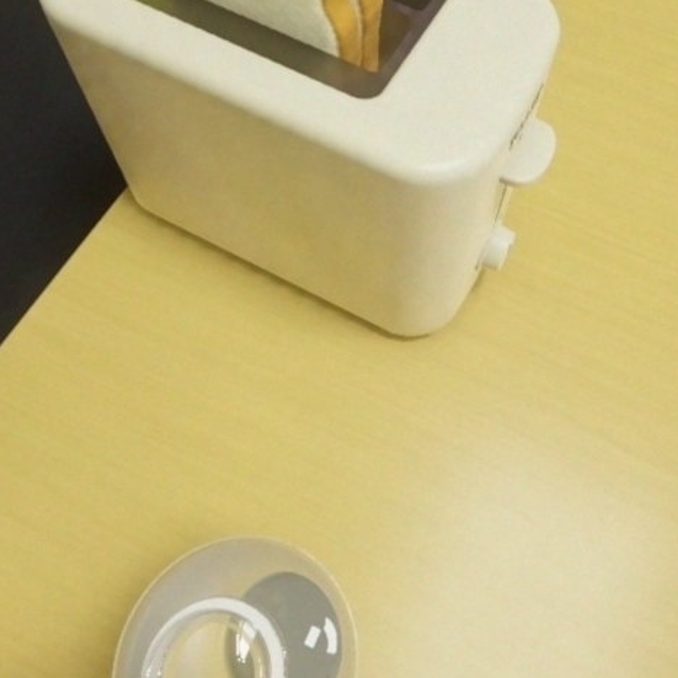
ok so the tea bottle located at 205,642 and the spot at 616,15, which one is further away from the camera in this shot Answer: spot at 616,15
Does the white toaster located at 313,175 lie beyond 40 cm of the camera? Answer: no
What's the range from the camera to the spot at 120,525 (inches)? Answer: 14.5
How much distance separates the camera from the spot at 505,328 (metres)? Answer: 0.403
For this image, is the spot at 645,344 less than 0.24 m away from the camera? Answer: no
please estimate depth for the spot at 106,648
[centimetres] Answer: 34.7
